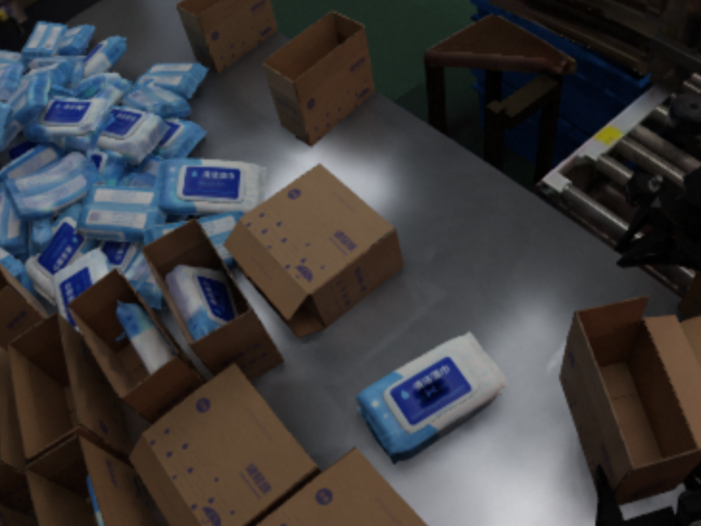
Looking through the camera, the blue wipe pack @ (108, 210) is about 0.93 m away.
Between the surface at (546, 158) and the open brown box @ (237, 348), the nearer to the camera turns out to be the open brown box @ (237, 348).
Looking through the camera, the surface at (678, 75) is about 1.04 m away.
